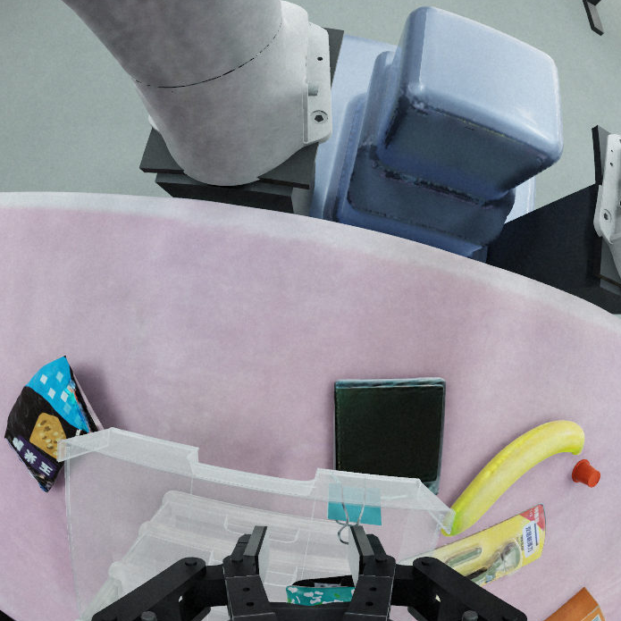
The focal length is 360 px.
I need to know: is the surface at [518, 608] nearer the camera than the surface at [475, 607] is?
no

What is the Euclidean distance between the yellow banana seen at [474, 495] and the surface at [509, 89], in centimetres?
43.2

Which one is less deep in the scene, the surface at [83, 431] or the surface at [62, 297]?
surface at [83, 431]

